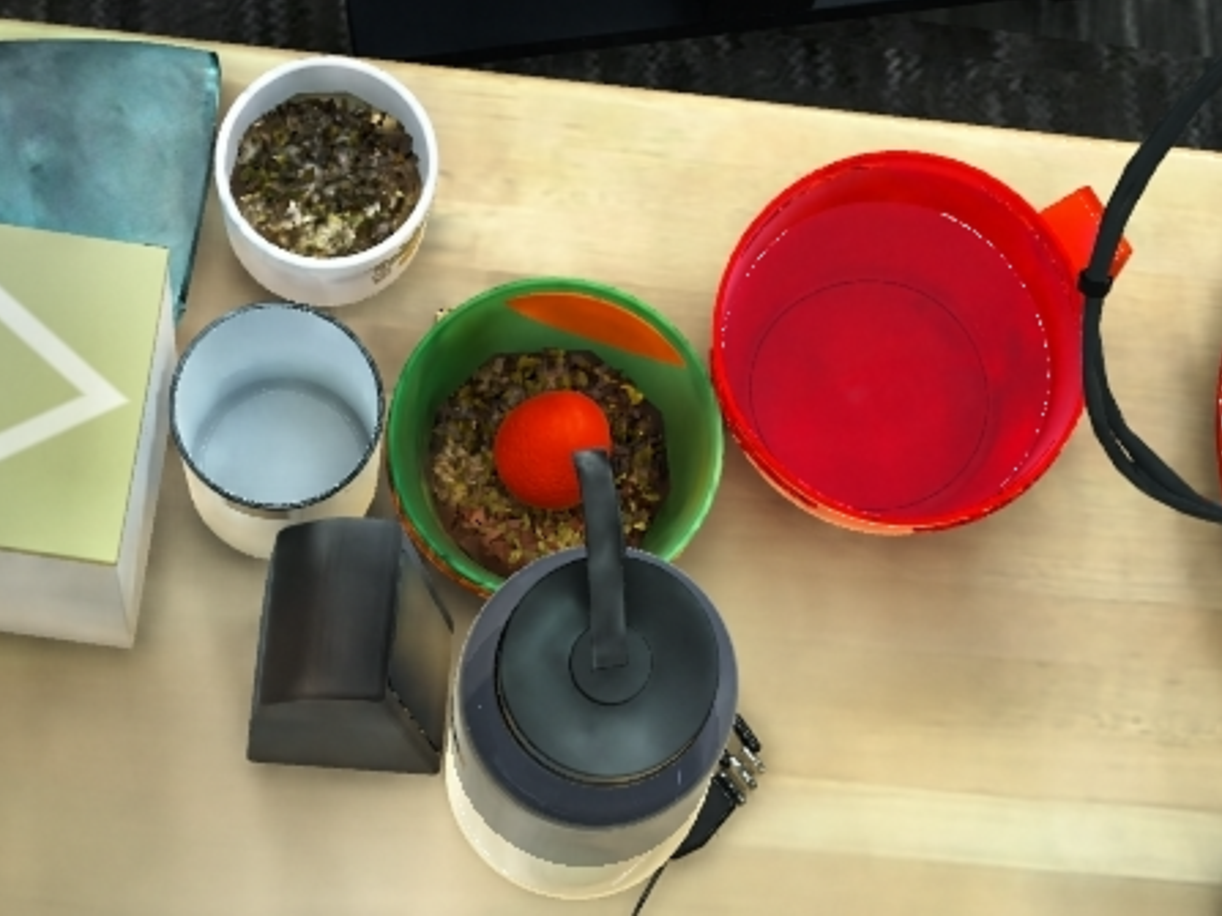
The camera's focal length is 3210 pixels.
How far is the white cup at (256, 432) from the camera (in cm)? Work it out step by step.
True span ≈ 7.5 cm
Edges: (181, 455), (382, 394)
Span in pixels = √((382 - 181)² + (455 - 394)²) = 210 px
Distance from the camera = focal length · true span / span in pixels = 3210 · 7.5 / 210 = 114.6 cm
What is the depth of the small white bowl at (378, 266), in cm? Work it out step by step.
True span ≈ 9.4 cm
Edges: (325, 55), (325, 306)
Span in pixels = 306 - 55 = 251 px
Distance from the camera = focal length · true span / span in pixels = 3210 · 9.4 / 251 = 120.2 cm
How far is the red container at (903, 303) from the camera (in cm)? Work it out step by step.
True span ≈ 14.4 cm
Edges: (881, 532), (919, 150)
Span in pixels = √((919 - 881)² + (532 - 150)²) = 384 px
Distance from the camera = focal length · true span / span in pixels = 3210 · 14.4 / 384 = 120.4 cm
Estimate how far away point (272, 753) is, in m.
1.142
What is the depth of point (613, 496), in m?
0.975
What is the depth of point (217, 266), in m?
1.215
